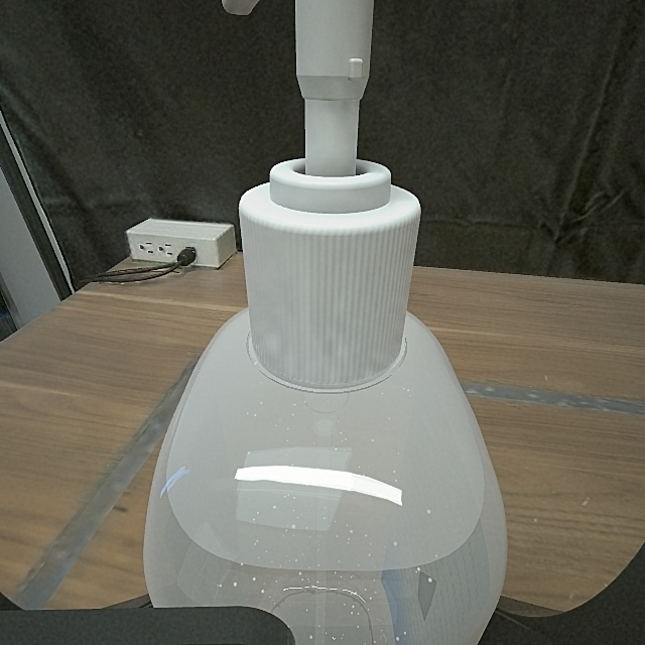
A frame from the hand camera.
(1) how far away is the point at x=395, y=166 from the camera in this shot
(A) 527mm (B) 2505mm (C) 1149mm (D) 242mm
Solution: A
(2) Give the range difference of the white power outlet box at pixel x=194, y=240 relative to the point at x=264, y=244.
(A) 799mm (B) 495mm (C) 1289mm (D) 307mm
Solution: B
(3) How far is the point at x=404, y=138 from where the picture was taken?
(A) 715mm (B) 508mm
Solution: B
